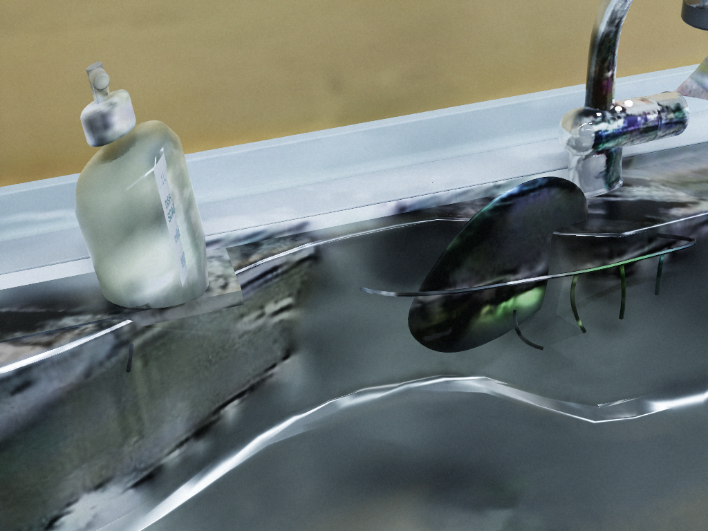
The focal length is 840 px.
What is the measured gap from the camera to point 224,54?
0.783 metres

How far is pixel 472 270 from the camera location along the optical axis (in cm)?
73.5

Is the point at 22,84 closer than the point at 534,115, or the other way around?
the point at 22,84

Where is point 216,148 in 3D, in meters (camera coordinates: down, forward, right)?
(-0.112, 0.808, -0.133)

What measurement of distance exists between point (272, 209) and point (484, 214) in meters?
0.201

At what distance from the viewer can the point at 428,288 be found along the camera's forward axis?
733mm

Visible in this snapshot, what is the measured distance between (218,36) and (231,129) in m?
0.090

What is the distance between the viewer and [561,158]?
84.3cm

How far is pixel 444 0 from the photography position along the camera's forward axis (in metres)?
0.822

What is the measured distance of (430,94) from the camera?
2.822 feet

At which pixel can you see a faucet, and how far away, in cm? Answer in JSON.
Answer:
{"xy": [587, 130], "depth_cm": 74.9}

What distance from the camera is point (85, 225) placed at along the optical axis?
25.41 inches

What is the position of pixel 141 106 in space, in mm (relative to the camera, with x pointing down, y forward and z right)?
(-148, 782, -198)

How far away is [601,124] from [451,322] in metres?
0.223

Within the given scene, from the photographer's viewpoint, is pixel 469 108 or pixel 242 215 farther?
pixel 469 108

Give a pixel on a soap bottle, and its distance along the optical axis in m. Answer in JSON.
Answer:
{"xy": [117, 211], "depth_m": 0.625}

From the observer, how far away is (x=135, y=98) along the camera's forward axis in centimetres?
77.7

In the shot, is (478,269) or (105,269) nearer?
(105,269)

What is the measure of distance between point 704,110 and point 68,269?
0.695m
